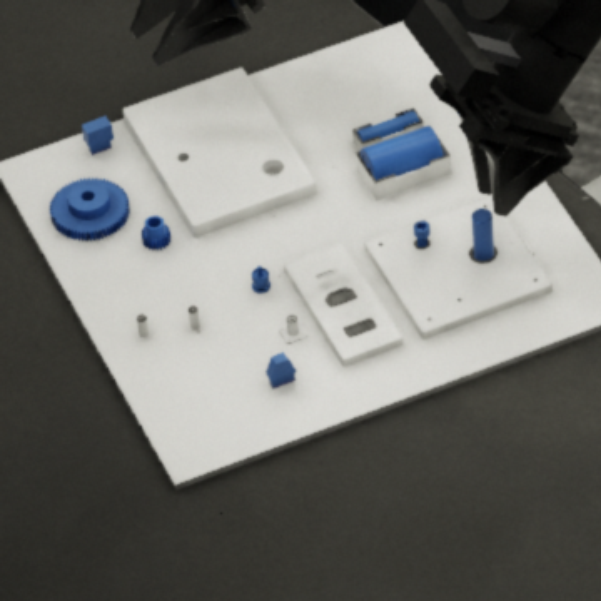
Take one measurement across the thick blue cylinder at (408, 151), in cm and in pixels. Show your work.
Actual size ≈ 6.0 cm
Opposite edges: (367, 166), (438, 141)
Apparent size = √((438 − 367)² + (166 − 141)²) = 75 px
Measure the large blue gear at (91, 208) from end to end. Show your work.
Actual size ≈ 6.2 cm
Opposite edges: (50, 217), (128, 201)
Apparent size = √((128 − 50)² + (217 − 201)²) = 80 px
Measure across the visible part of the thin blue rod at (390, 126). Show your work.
Actual size ≈ 5.1 cm
Opposite edges: (360, 137), (418, 117)
Apparent size = √((418 − 360)² + (137 − 117)²) = 61 px
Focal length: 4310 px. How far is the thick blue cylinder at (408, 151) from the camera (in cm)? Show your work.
Depth = focal length × actual size ÷ apparent size = 4310 × 6.0 ÷ 75 = 344.8 cm
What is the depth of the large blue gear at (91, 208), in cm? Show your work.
Depth = focal length × actual size ÷ apparent size = 4310 × 6.2 ÷ 80 = 334.0 cm
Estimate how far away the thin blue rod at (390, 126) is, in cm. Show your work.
Depth = focal length × actual size ÷ apparent size = 4310 × 5.1 ÷ 61 = 360.3 cm
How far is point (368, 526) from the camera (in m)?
3.184
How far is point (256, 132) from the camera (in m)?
3.448
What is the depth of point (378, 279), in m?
3.349
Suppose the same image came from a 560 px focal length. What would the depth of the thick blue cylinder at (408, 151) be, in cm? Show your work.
Depth = focal length × actual size ÷ apparent size = 560 × 6.0 ÷ 75 = 44.8 cm
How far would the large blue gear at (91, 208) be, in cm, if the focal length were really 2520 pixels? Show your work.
Depth = focal length × actual size ÷ apparent size = 2520 × 6.2 ÷ 80 = 195.3 cm
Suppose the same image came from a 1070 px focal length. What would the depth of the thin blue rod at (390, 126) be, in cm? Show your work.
Depth = focal length × actual size ÷ apparent size = 1070 × 5.1 ÷ 61 = 89.5 cm
